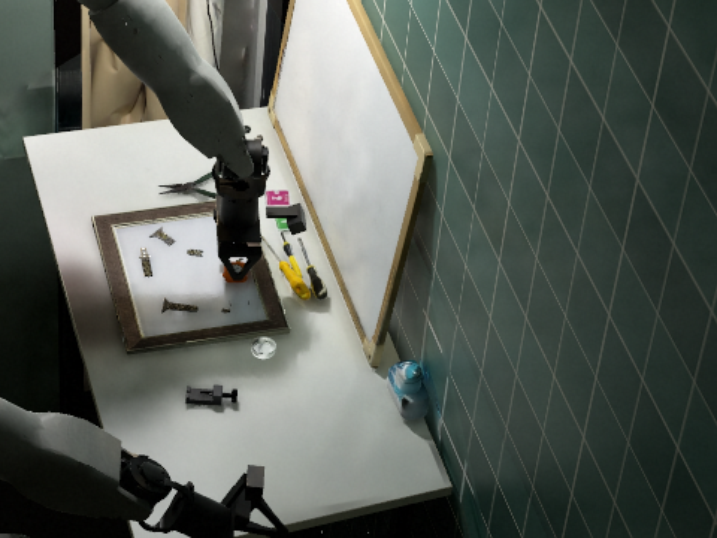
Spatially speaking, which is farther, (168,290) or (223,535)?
(168,290)

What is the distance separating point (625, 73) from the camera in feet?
8.385

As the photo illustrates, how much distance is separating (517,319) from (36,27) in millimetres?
1158

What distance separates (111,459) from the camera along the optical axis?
299.5cm

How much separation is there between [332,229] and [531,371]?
765mm

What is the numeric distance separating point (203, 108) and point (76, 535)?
3.659 ft

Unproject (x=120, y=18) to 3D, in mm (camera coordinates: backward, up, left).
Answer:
(-3349, 358, 341)

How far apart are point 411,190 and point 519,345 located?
393 millimetres

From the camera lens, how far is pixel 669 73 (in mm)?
2437

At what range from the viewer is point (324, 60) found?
3681 mm

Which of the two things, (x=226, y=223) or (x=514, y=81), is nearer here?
(x=514, y=81)

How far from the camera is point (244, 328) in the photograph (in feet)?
11.752

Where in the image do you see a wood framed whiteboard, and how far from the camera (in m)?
[365,198], 3.539 m

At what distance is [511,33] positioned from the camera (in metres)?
2.894

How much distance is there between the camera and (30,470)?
2953 millimetres

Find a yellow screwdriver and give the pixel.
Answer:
[289,272]

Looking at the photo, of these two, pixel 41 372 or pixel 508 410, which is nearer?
pixel 508 410

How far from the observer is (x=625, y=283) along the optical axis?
2.643m

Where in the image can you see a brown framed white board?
(169,334)

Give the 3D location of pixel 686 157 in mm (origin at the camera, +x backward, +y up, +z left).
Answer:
(-2426, 115, -339)
